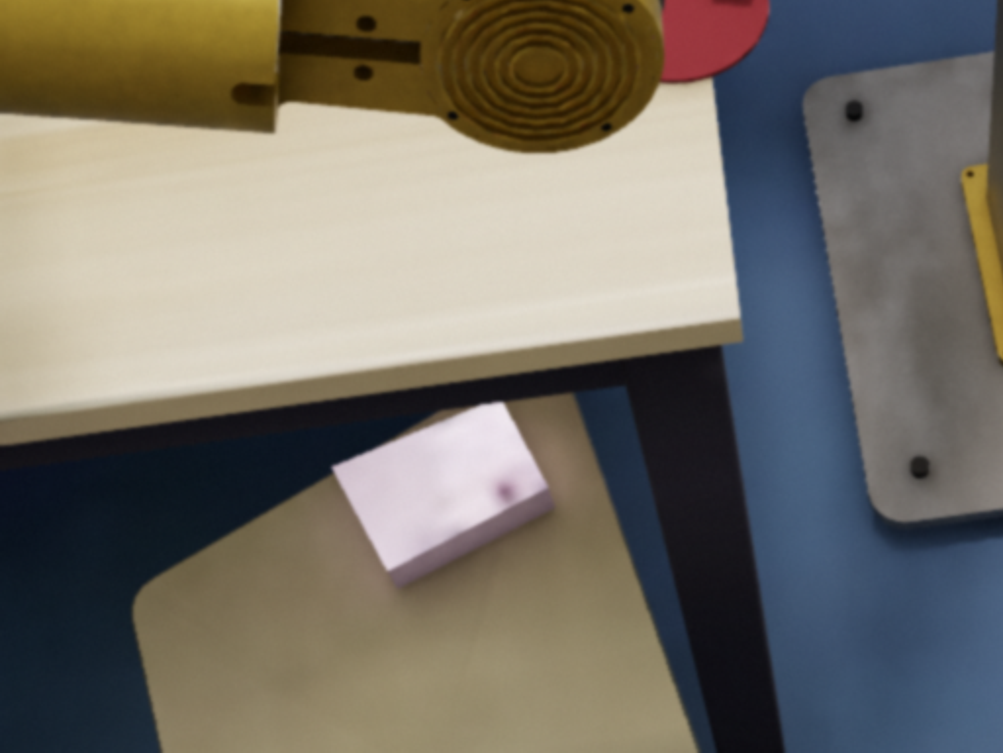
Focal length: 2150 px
Quick check: width of the pale pink block (centimeters)?
Close to 11 centimetres.
